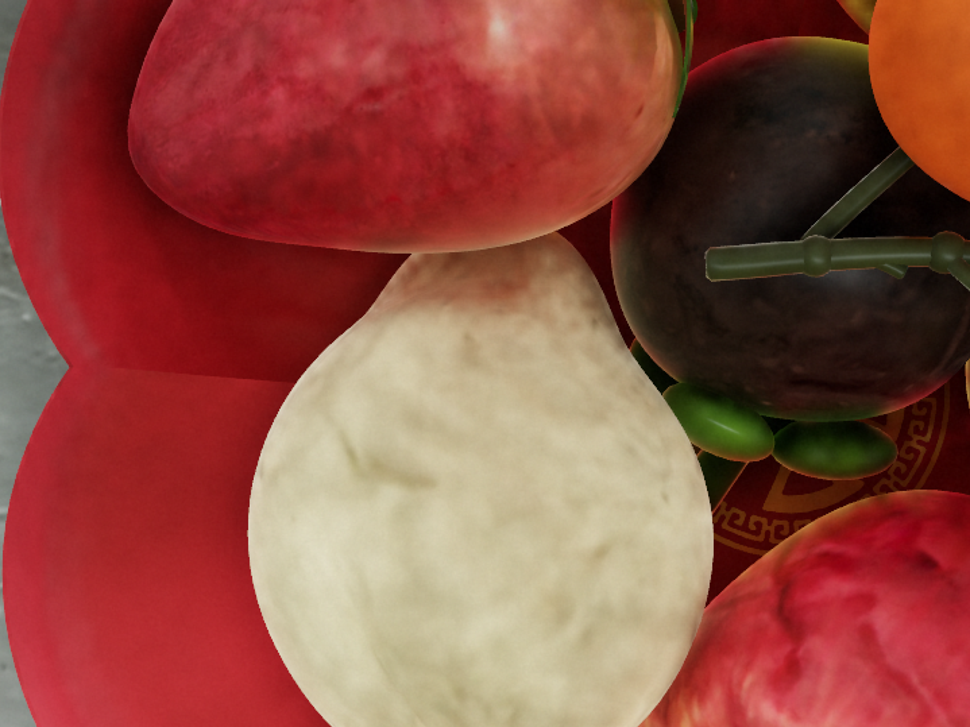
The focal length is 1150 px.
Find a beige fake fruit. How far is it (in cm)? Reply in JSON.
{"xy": [490, 629], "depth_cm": 14.0}
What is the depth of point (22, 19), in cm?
15.9
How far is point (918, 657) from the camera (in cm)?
14.1
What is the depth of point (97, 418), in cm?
16.4
